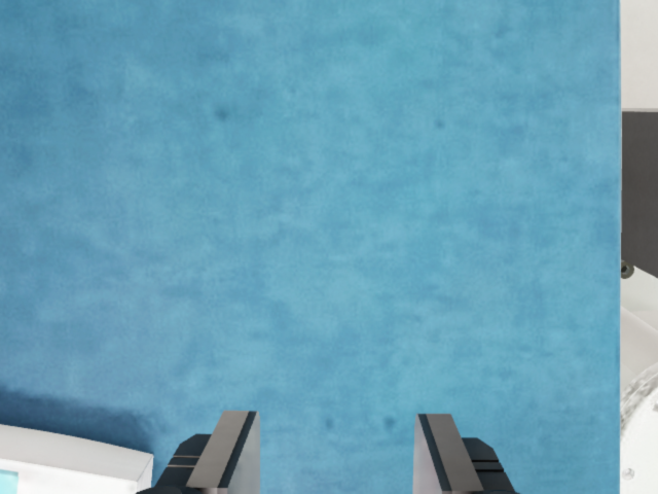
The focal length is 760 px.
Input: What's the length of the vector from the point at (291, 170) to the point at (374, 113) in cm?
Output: About 5.2 centimetres, straight-line.
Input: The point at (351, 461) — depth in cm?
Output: I'd estimate 42.8 centimetres.
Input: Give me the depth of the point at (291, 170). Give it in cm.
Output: Depth: 39.8 centimetres.
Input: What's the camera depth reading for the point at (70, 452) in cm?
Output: Estimated at 40.4 centimetres.
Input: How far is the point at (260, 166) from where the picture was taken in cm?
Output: Approximately 39.7 centimetres.
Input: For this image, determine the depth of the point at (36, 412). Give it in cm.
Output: Somewhere near 42.2 centimetres.
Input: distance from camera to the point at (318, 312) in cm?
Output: Roughly 41.2 centimetres from the viewpoint.
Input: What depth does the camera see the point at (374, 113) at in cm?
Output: Roughly 39.2 centimetres from the viewpoint.
